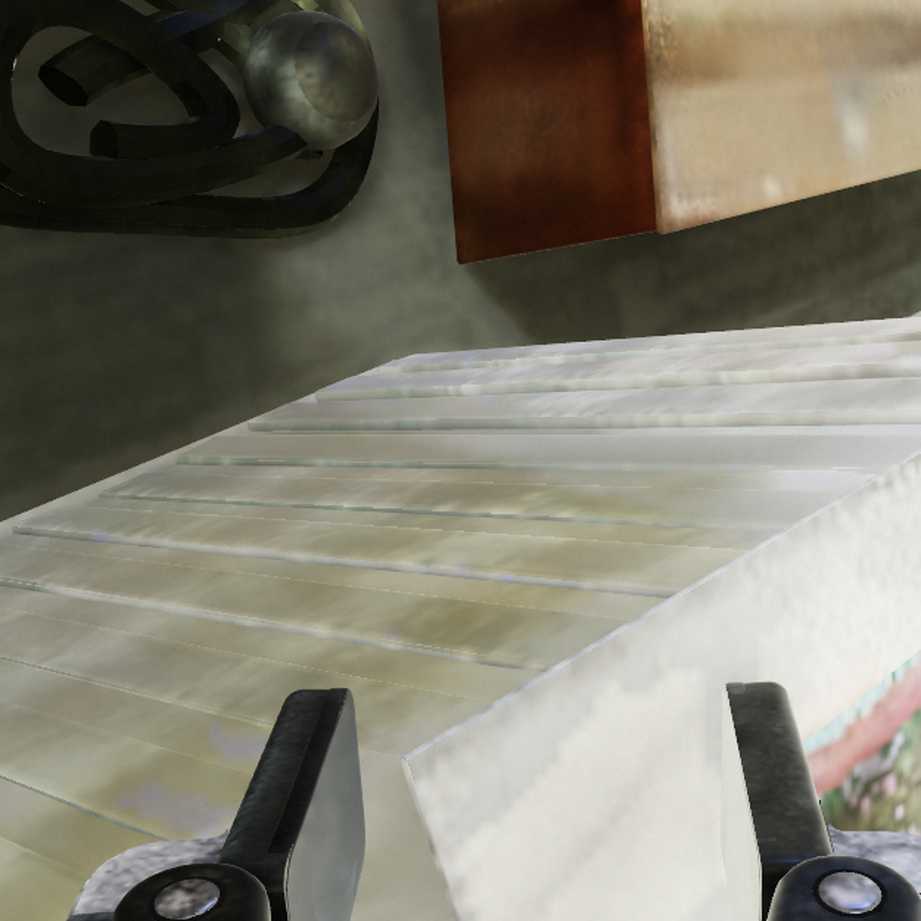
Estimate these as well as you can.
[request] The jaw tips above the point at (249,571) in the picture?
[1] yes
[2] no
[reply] 2
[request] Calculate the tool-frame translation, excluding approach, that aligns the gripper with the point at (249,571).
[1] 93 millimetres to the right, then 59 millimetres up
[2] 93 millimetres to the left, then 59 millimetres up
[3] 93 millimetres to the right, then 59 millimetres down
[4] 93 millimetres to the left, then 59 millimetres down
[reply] 4
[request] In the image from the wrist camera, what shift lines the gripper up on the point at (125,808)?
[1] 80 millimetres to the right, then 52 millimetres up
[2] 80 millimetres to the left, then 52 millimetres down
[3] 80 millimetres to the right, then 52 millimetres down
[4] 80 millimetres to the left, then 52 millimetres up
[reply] 2
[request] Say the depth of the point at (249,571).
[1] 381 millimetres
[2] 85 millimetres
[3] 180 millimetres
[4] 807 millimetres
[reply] 1
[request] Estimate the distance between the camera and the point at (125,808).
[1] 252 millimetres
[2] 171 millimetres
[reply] 1
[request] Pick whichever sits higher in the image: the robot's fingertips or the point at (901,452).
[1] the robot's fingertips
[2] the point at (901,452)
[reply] 2
